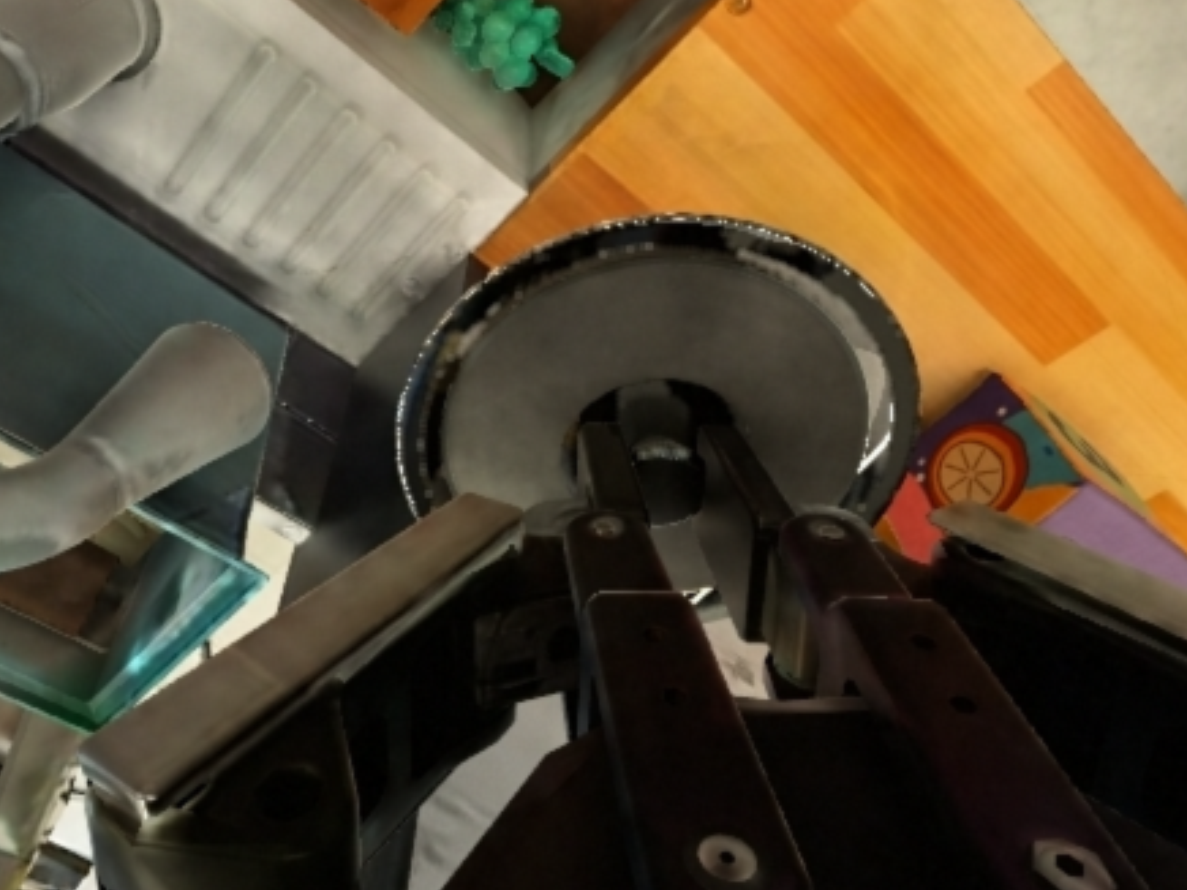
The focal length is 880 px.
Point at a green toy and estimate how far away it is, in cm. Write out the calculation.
Pixel: (499, 47)
Edge pixels: (471, 70), (533, 8)
Apparent size = √((533 − 471)² + (70 − 8)²) = 88 px
Actual size ≈ 3.8 cm
Distance from the camera = focal length × actual size / apparent size = 880 × 3.8 / 88 = 38.0 cm
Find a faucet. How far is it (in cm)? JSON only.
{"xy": [80, 34], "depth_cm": 27.0}
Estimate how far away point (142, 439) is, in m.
0.200
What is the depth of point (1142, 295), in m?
0.363
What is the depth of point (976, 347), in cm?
38.0
